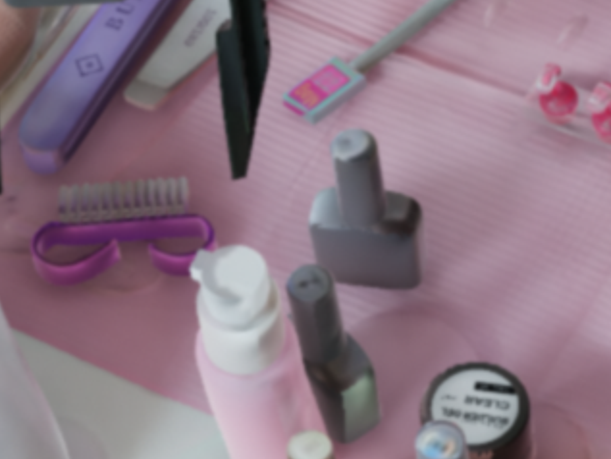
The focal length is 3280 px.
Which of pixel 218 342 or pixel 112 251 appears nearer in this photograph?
pixel 218 342

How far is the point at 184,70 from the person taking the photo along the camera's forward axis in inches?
47.27

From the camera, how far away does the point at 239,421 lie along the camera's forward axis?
1.045 m

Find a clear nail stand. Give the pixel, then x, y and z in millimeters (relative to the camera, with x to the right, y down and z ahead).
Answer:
(554, 107), at (88, -43, 1163)

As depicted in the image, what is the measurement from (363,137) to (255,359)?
105 mm

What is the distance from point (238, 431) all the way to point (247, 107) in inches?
4.59

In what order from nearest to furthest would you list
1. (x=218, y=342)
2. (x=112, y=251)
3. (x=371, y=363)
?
(x=218, y=342)
(x=371, y=363)
(x=112, y=251)

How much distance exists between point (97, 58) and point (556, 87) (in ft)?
0.556

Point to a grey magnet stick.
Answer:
(332, 80)

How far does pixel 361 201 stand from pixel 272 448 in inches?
3.72

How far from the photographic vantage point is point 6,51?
1193 mm

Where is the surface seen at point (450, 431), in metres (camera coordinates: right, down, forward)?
(0.045, 0.063, 1.019)

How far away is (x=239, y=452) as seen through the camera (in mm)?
1069

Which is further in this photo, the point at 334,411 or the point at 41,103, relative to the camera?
the point at 41,103

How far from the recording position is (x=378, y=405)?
109.7 centimetres

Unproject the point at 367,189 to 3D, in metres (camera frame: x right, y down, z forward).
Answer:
(0.021, -0.013, 1.096)

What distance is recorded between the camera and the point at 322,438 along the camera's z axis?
102.2 cm

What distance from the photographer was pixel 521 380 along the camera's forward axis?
1075 mm

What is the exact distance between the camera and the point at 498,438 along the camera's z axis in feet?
3.484

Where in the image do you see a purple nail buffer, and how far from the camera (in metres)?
(99, 66), 1.195 metres
